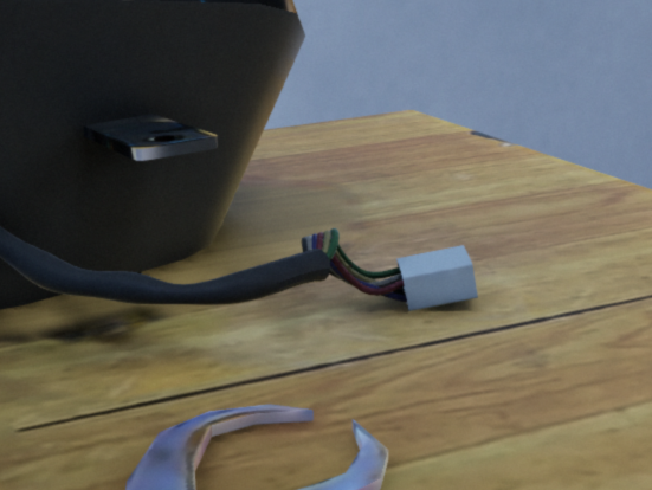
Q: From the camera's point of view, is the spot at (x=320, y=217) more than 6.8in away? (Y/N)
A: Y.
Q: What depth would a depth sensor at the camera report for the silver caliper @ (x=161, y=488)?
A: 9.5in.
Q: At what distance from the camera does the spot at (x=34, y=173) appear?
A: 13.2in.
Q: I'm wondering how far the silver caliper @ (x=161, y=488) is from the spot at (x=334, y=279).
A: 5.5in.
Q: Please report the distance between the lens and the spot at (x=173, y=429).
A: 10.5in.
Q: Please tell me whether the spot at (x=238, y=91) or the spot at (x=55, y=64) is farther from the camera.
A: The spot at (x=238, y=91).
